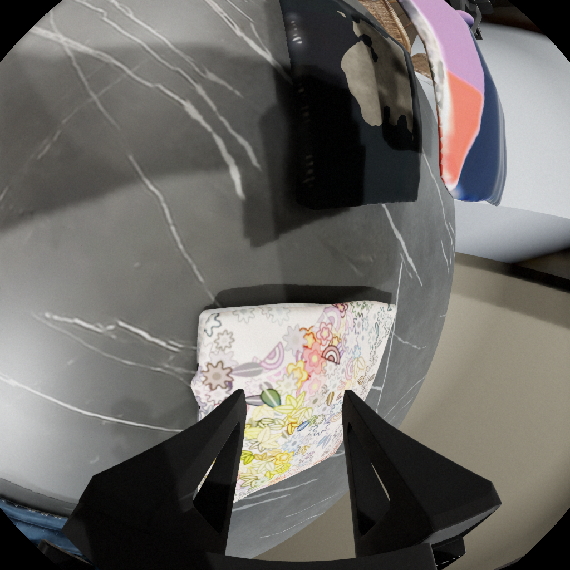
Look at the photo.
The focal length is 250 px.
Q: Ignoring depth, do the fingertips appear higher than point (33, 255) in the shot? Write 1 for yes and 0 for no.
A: 0
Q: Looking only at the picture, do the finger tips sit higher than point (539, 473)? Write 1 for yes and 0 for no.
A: 1
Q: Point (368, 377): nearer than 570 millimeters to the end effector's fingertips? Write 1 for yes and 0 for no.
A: 1
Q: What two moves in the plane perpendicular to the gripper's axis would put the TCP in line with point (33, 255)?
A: 173 millimeters to the left and 67 millimeters up
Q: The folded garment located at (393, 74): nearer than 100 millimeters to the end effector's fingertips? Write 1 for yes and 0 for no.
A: 0
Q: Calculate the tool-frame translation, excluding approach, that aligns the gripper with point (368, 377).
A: 111 millimeters to the right and 158 millimeters down
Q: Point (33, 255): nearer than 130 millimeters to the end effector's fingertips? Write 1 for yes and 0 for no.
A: 0
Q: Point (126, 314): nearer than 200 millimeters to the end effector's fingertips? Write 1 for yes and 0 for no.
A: 1
